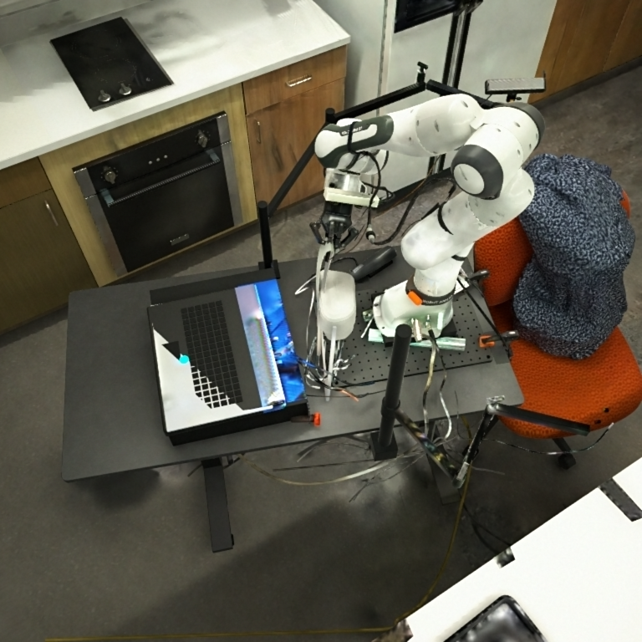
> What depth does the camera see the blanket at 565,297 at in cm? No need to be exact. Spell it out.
two hundred two centimetres
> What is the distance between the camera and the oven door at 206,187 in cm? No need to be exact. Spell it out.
two hundred sixty-three centimetres
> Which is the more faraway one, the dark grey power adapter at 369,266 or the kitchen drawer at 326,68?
the kitchen drawer
